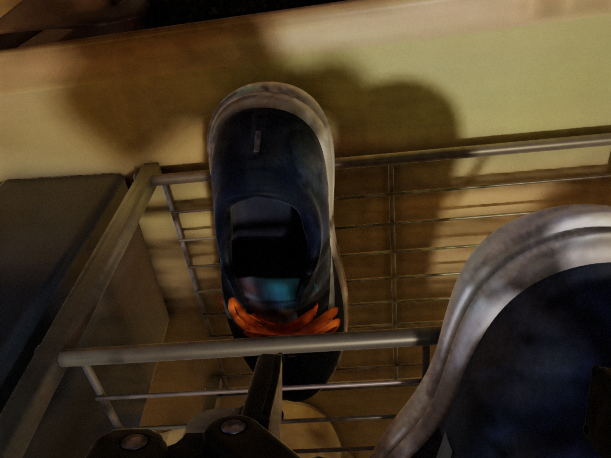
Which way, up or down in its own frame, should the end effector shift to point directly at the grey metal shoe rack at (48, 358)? down
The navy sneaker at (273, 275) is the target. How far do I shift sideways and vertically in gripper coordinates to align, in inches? left: 3.1 and down: 2.4
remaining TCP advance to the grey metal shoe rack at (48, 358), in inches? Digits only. 4.6
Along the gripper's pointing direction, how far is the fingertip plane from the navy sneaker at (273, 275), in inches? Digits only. 12.2
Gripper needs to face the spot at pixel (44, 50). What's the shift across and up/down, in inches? left: 10.1 and up: 5.1
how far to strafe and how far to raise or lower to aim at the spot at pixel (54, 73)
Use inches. left: 10.0 and up: 4.4
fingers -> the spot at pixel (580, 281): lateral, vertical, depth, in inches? right: 2.3, up: 0.8 and forward: 1.2
